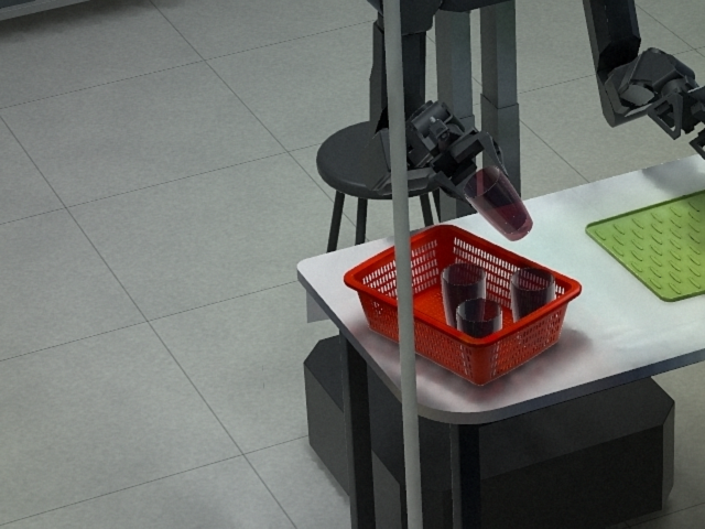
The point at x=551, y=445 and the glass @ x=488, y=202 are 0.84 m apart.
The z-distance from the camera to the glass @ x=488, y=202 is 4.37 m.
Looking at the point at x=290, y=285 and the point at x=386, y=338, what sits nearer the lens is the point at x=386, y=338.
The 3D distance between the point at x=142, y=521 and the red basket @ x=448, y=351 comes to 1.19 m.
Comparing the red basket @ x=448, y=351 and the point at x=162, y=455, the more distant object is the point at x=162, y=455.
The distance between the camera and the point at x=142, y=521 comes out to 5.31 m.
